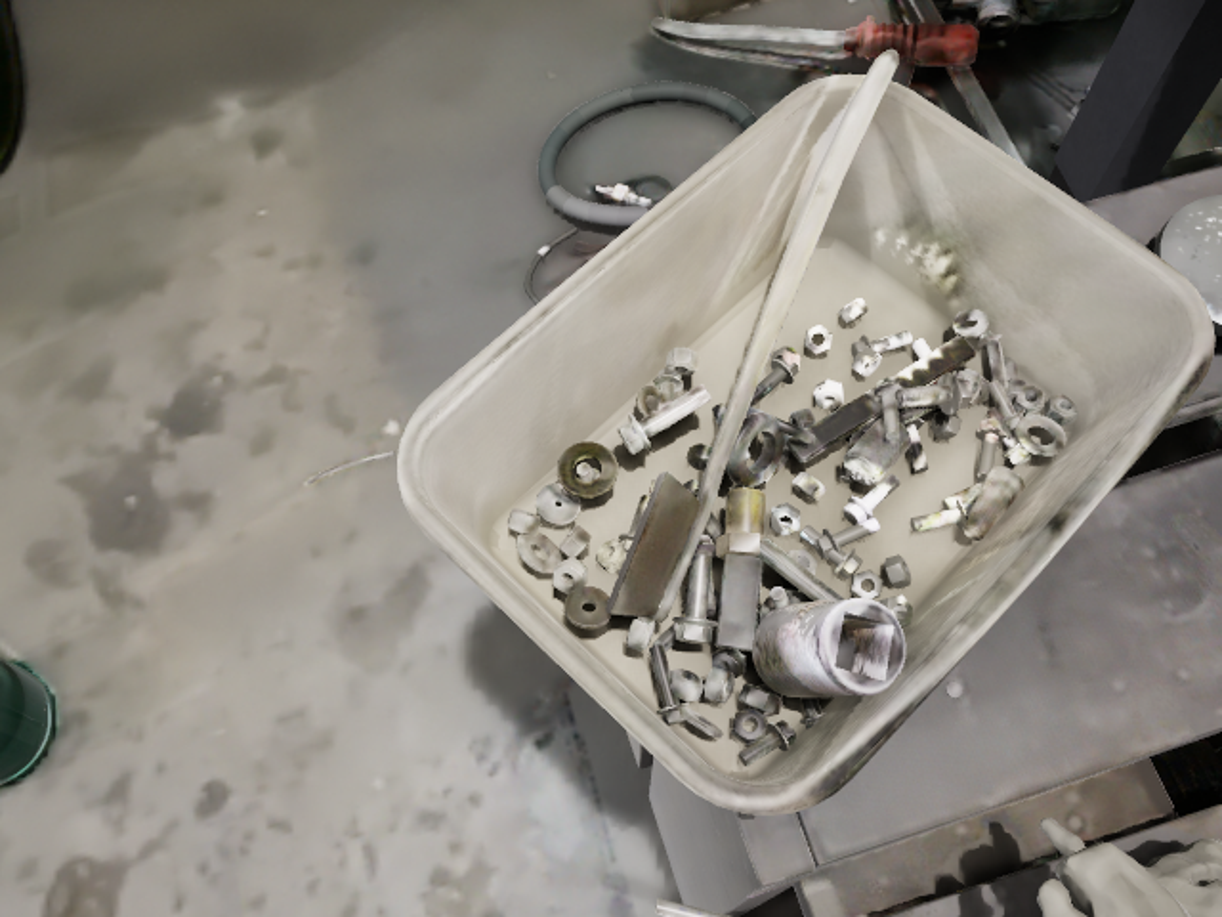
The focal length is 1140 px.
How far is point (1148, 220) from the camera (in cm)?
37.3
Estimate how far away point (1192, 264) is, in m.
0.346
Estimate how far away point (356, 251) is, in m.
0.771
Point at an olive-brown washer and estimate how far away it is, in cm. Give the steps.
Pixel: (594, 490)
Opposite edges: (557, 469), (618, 469)
Size in pixels = 618 − 557 = 61 px
Real size ≈ 1.7 cm
Depth = focal length × real size / size in pixels = 1140 × 1.7 / 61 = 31.8 cm
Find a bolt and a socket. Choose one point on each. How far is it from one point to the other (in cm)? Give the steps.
Bolt: pixel (948, 396), depth ≈ 32.2 cm
Socket: pixel (789, 635), depth ≈ 27.1 cm
Offset across the image ≈ 8.0 cm
Depth offset = 32.2 − 27.1 = 5.1 cm
Total distance = √(offset across the image² + depth offset²) = √(8.0² + 5.1²) = 9.5 cm
